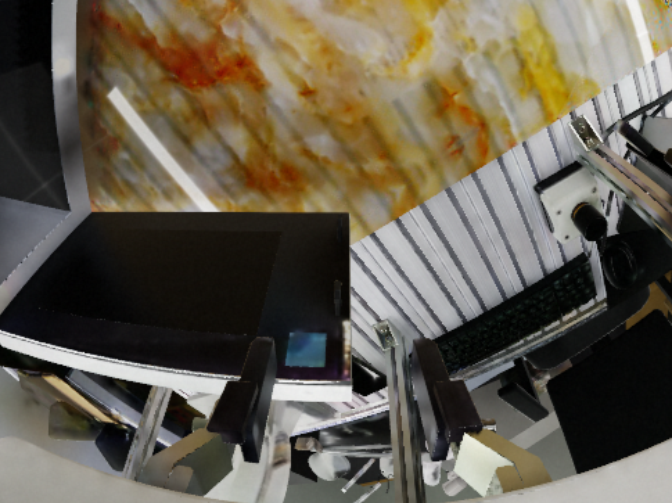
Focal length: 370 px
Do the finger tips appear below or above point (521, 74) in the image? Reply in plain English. The finger tips appear below point (521, 74) in the image.
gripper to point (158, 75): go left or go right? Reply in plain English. To reach point (158, 75), the hand has to go left.
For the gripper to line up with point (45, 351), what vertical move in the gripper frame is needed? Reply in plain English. The up/down offset of point (45, 351) from the tool axis, in the gripper frame, is 0.084 m down.
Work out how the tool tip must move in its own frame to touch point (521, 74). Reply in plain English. My fingers reach point (521, 74) once I move 0.208 m right, 0.172 m up and 0.276 m forward.
